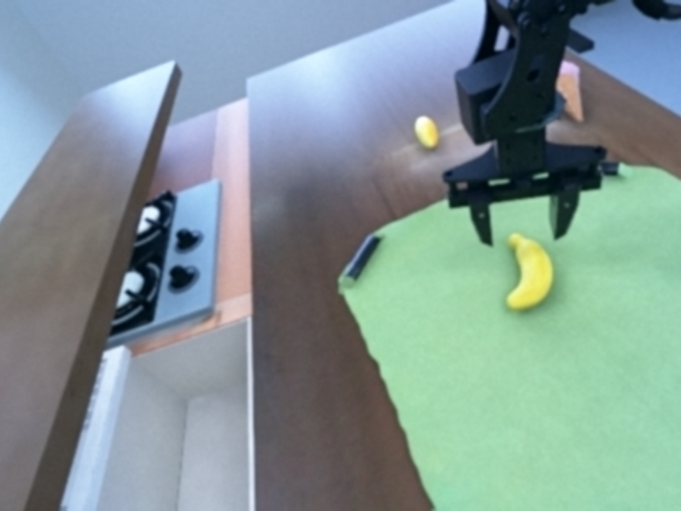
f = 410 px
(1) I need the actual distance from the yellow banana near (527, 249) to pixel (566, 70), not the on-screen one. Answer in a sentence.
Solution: They're about 25.5 centimetres apart.
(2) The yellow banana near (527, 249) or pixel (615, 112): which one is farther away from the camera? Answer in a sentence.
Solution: Pixel (615, 112) sits farther back.
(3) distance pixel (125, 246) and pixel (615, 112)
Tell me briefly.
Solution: About 52.1 centimetres.
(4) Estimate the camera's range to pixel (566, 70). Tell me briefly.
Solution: Somewhere near 44.5 centimetres.
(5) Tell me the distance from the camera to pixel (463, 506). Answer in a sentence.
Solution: Its depth is about 23.8 centimetres.
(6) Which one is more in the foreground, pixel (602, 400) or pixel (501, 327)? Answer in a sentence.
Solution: The closer one is pixel (602, 400).
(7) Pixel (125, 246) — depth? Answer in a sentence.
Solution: The camera is 41.3 centimetres from pixel (125, 246).
